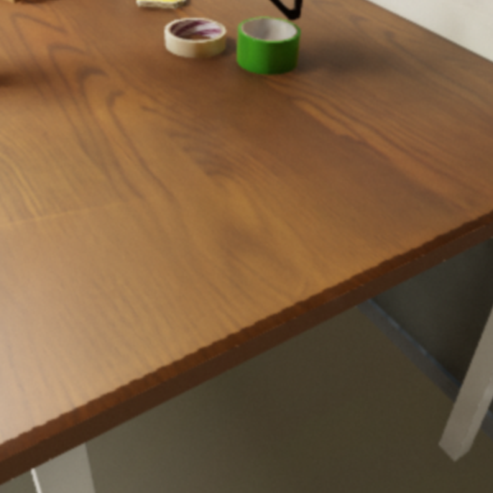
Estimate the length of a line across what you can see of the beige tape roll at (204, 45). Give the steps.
Physical span: about 8.4 cm
Opposite edges: (166, 37), (225, 37)
Span in pixels = 225 - 166 = 59 px
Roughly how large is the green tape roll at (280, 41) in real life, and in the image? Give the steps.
Physical span: about 8.7 cm
Opposite edges: (236, 43), (298, 48)
Span in pixels = sqrt((298 - 236)^2 + (48 - 43)^2) = 62 px
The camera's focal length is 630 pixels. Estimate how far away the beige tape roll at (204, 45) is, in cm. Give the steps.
Distance = focal length * physical span / span in pixels = 630 * 8.4 / 59 = 89.7 cm
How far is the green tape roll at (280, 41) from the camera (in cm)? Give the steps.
Distance = focal length * physical span / span in pixels = 630 * 8.7 / 62 = 88.4 cm
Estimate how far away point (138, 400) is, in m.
0.455
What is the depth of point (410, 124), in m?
0.790
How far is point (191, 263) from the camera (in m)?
0.562
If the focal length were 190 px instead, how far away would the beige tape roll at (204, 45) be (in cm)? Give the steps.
Distance = focal length * physical span / span in pixels = 190 * 8.4 / 59 = 27.1 cm
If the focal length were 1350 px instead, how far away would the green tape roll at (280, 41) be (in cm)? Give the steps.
Distance = focal length * physical span / span in pixels = 1350 * 8.7 / 62 = 189.4 cm
